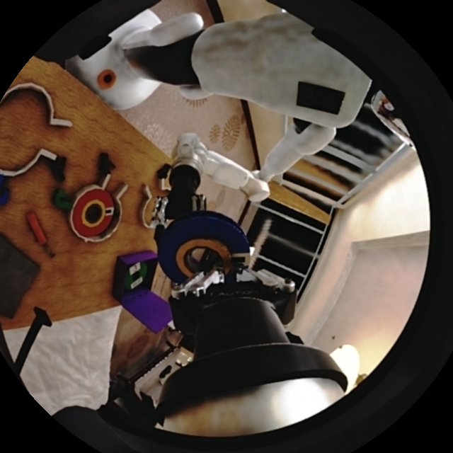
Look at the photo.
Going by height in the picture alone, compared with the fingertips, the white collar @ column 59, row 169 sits higher.
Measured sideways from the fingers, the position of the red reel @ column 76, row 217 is 0.341 metres to the left.
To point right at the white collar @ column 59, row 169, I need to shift 0.330 metres to the left and 0.161 metres up.
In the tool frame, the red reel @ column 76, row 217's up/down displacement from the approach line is 0.061 metres up.
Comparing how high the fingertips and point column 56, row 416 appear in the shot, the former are higher.
